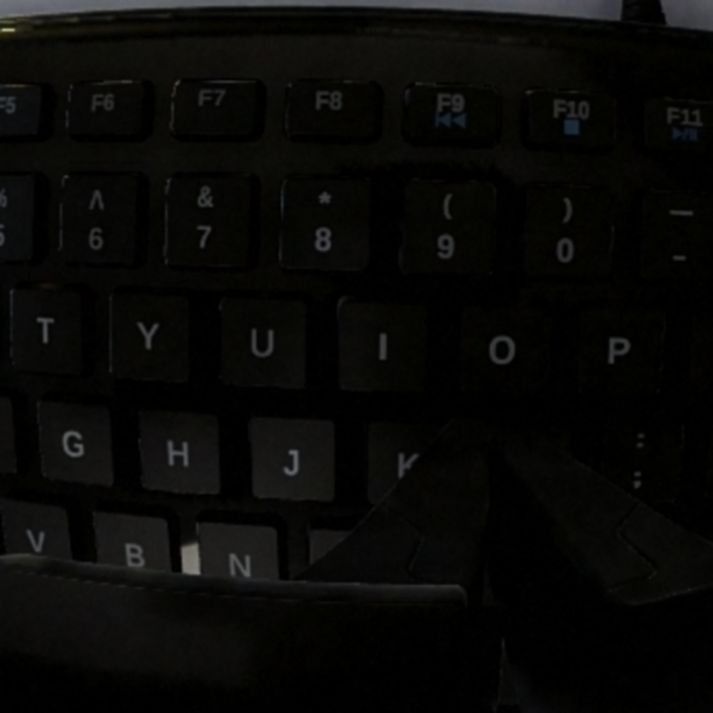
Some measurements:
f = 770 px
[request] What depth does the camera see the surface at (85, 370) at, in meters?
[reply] 0.125 m.
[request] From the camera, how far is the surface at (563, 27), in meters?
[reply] 0.115 m.
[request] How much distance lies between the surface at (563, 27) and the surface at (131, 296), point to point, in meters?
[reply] 0.083 m.
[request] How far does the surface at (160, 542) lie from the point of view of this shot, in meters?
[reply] 0.129 m.
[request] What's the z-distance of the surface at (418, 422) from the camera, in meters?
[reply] 0.122 m.
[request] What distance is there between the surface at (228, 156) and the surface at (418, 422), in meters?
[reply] 0.052 m.
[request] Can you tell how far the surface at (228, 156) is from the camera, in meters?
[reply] 0.120 m.
